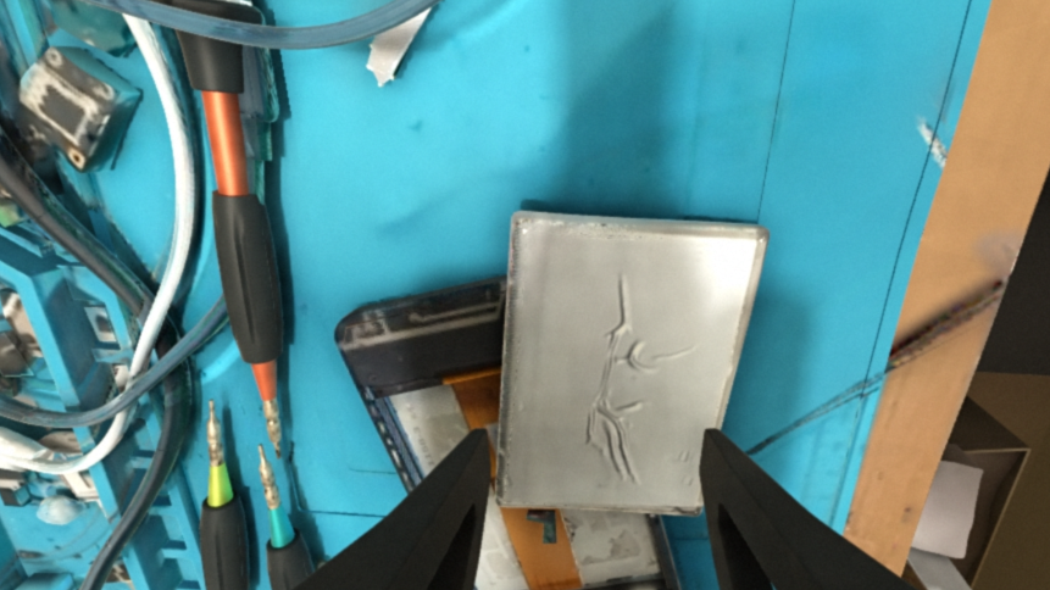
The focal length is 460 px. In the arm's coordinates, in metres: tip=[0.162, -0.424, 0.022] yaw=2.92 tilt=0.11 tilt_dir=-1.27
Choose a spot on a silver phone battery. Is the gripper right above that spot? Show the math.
Silver phone battery: at (639, 350)
Spot straight below the gripper: (597, 409)
Gap right in the picture ~ 0.011 m
Gap up in the picture ~ 0.017 m
Picture right, in the arm's axes = (cos(yaw), sin(yaw)) = (cos(2.92), sin(2.92)) = (-0.976, 0.220)
Picture up, in the arm's axes = (-sin(yaw), cos(yaw)) = (-0.220, -0.976)
Move = gap right * picture right + gap up * picture up = 0.011 * (-0.976, 0.220) + 0.017 * (-0.220, -0.976) = (-0.014, -0.014) m
Goal = tip + move = (0.162, -0.424) + (-0.014, -0.014) = (0.148, -0.438) m
Distance to move = sqrt((-0.014)**2 + (-0.014)**2) = 0.01980 m
Lined up (within 0.02 m)? 0.01980 < 0.02, so yes
